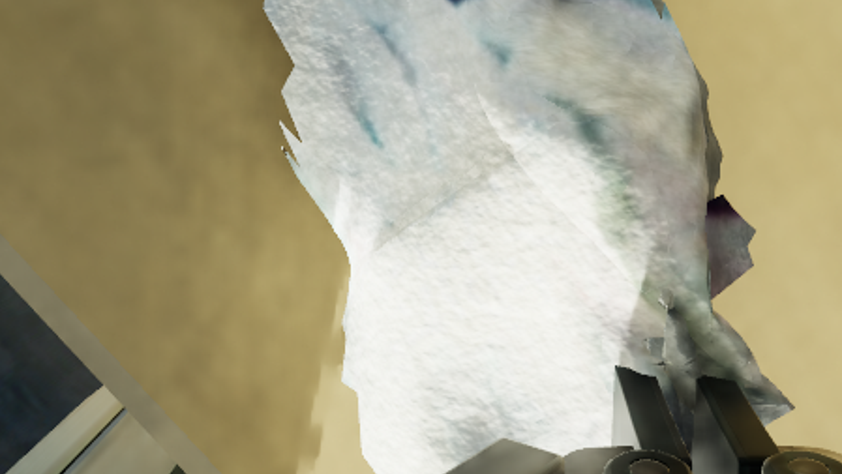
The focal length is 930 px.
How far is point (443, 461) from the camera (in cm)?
17.6
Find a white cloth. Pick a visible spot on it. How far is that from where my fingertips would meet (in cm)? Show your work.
Where the fingertips would meet: at (667, 415), depth ≈ 16.8 cm
White cloth: at (458, 102), depth ≈ 17.5 cm
Forward = object depth − fingertip depth = 17.5 − 16.8 = 0.7 cm
Right of the fingertips ≈ -3.8 cm
Down from the fingertips ≈ -5.8 cm
Straight-line distance = √(forward² + right² + down²) = √(0.7² + (-3.8)² + (-5.8)²) = 7.0 cm
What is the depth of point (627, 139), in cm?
16.0
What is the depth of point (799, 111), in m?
0.229
